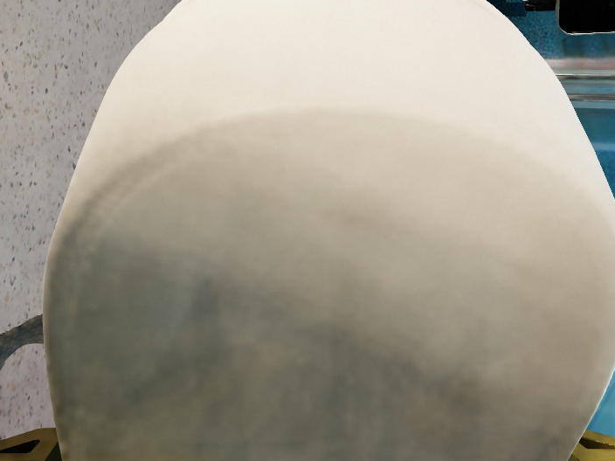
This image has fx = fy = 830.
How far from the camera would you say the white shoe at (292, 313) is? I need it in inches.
4in.
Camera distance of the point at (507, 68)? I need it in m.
0.10m.
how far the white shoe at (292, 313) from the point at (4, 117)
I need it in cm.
34cm.
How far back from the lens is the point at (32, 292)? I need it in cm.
44cm.
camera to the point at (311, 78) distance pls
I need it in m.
0.09m.
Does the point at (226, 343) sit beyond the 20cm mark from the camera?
No.
